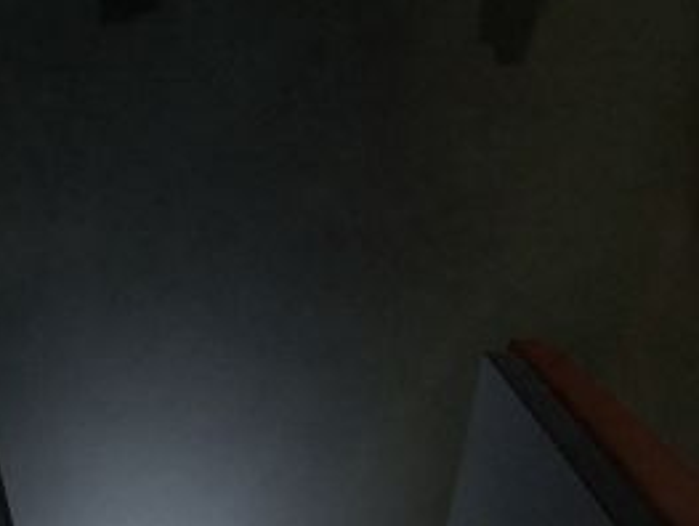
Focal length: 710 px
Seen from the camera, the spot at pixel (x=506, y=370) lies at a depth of 2.4 inches.
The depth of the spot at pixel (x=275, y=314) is 4.4 inches.
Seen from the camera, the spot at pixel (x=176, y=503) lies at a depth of 4.8 inches.
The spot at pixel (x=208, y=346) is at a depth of 4.4 inches.
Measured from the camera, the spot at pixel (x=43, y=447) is 4.5 inches away.
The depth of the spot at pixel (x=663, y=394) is 4.9 inches.
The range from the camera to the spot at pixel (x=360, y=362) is 4.5 inches.
